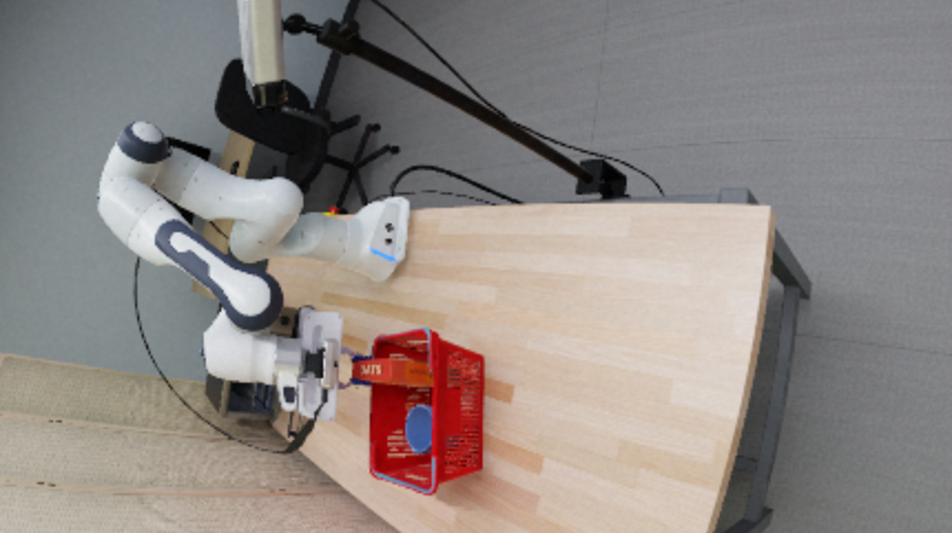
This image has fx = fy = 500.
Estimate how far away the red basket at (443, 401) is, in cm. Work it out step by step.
True size ≈ 29.3 cm
Opposite edges: (427, 327), (427, 495)
Size in the image = 495 - 327 = 168 px
Depth = focal length × true size / size in the image = 500 × 29.3 / 168 = 87.2 cm
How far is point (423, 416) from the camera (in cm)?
98.4
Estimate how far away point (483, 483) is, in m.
0.938
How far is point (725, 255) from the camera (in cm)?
67.2
